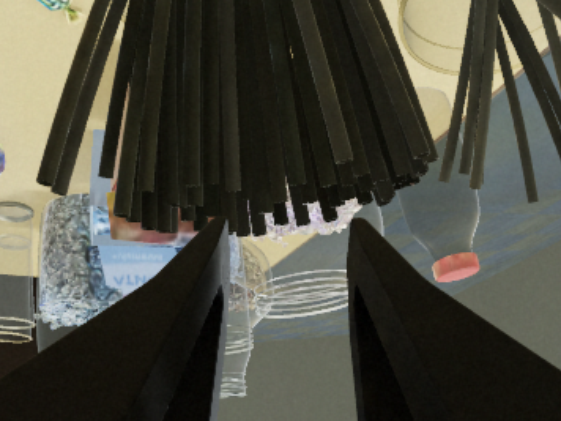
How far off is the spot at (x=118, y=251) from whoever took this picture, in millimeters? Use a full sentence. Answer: The distance from the camera to the spot at (x=118, y=251) is 528 millimeters.
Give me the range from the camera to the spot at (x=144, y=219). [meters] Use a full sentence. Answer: The depth of the spot at (x=144, y=219) is 0.189 meters.
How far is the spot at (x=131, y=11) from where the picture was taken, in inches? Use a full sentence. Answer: The spot at (x=131, y=11) has a depth from the camera of 7.5 inches.
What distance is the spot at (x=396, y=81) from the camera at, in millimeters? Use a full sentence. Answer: Seen from the camera, the spot at (x=396, y=81) lies at a depth of 171 millimeters.
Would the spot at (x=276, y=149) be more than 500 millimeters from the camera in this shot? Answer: no
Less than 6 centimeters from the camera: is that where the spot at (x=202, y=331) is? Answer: no
